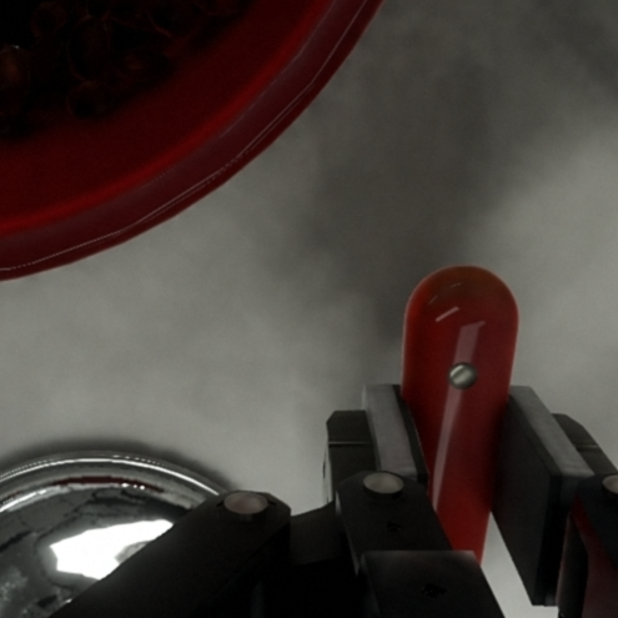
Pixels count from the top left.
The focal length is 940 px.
The distance from the camera to the surface at (556, 117) is 7.5 in.
The distance from the camera to the surface at (46, 261) is 5.4 in.
The distance from the camera to the surface at (386, 483) is 4.8 in.
The distance from the camera to the surface at (207, 548) is 4.3 in.
